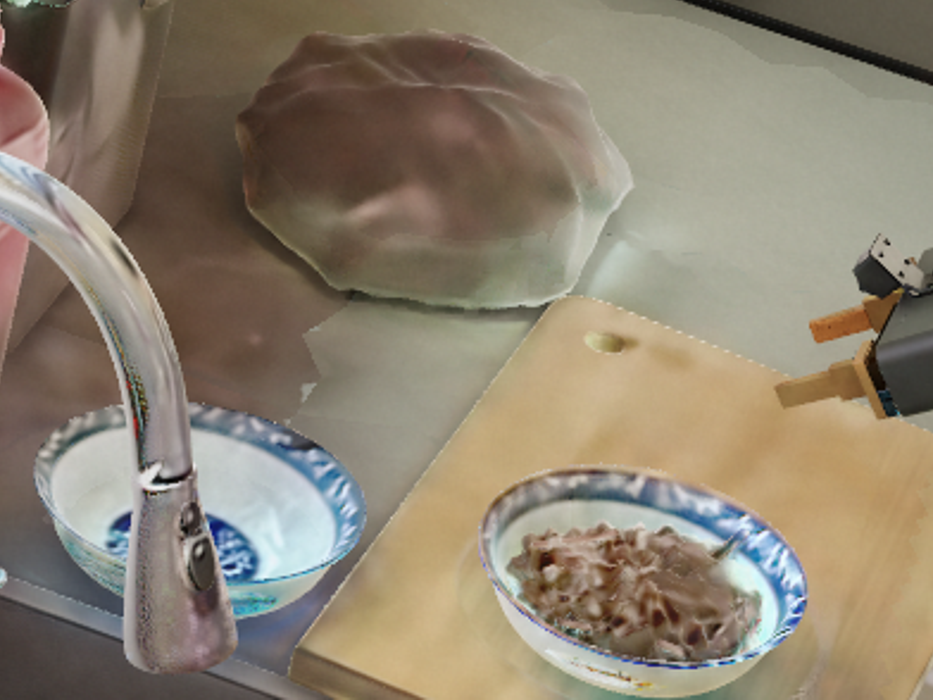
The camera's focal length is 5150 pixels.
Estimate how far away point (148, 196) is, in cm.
308.9
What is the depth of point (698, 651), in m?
2.668
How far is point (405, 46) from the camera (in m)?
3.157
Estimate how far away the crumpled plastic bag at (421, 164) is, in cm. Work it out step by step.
Real size ~ 24.4 cm
Edges: (238, 138), (625, 194)
Size in the image = sqrt((625 - 238)**2 + (194 - 138)**2) = 391 px
Depth = focal length * real size / size in the image = 5150 * 24.4 / 391 = 321.4 cm
